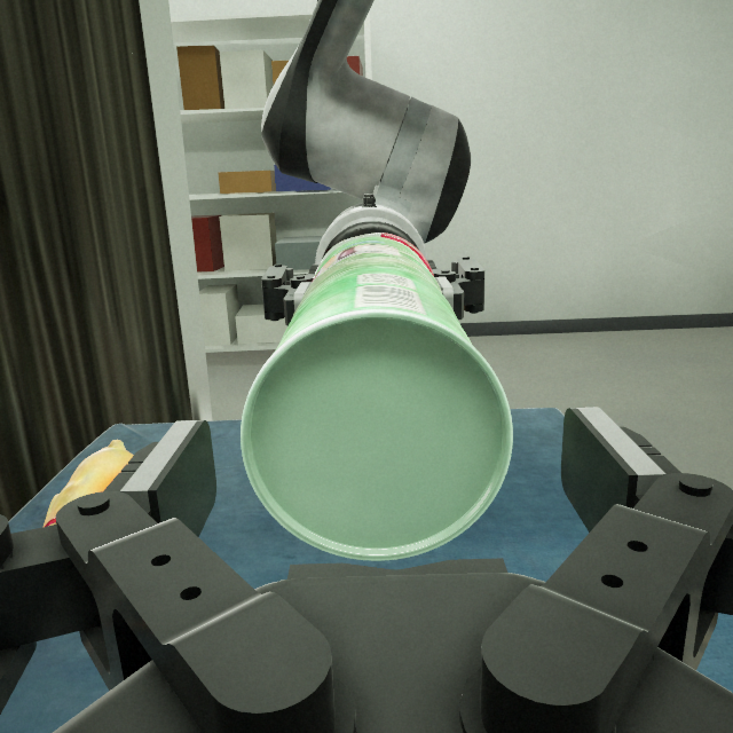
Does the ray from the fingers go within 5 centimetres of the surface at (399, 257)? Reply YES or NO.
YES
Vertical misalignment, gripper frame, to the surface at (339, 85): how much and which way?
13.4 centimetres up
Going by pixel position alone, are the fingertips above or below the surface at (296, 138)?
Below
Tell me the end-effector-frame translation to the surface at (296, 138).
6.4 centimetres to the left / 9.5 centimetres up / 38.7 centimetres forward
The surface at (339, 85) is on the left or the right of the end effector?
Left
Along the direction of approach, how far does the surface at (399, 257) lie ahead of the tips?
12.1 centimetres
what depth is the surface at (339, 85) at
48.9 centimetres
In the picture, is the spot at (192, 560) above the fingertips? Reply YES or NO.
NO
